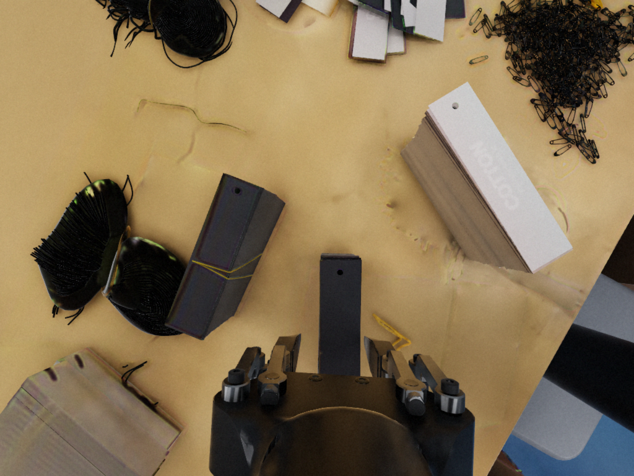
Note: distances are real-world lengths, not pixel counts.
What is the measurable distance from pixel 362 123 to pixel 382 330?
0.693 ft

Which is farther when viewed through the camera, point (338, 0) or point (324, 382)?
point (338, 0)

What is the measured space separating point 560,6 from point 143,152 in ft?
1.465

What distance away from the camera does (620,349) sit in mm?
477

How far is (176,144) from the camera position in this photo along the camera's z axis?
31.4 centimetres

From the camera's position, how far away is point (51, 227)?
0.318 meters

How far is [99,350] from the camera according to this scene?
0.313 m

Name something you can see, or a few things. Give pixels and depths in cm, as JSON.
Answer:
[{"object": "white paper tag", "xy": [550, 241], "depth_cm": 19.2}, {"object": "dark tag", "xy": [340, 287], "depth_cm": 22.8}]

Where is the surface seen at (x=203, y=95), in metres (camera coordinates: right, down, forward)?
(-0.119, -0.149, 0.314)

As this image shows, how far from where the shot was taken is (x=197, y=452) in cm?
30.8

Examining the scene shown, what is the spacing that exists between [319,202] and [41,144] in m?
0.302

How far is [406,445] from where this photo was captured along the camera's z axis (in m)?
0.074

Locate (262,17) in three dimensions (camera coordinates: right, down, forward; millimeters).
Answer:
(-57, -230, 314)

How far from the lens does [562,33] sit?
0.972 ft

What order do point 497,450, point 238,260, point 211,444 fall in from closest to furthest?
point 211,444, point 238,260, point 497,450

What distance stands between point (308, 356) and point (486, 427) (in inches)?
7.45

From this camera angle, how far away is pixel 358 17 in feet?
1.000

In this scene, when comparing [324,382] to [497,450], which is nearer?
[324,382]
